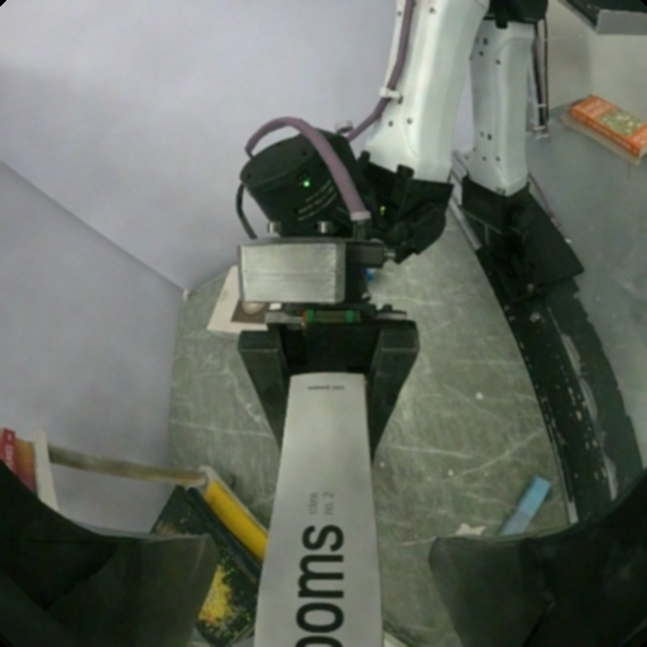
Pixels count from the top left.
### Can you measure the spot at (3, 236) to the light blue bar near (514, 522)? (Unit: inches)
37.2

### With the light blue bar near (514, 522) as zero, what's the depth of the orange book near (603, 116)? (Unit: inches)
4.5

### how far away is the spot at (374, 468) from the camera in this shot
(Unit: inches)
15.6

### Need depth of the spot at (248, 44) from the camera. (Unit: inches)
13.8

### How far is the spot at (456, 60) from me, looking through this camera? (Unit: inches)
6.3

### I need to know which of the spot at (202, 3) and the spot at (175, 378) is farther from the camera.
spot at (175, 378)

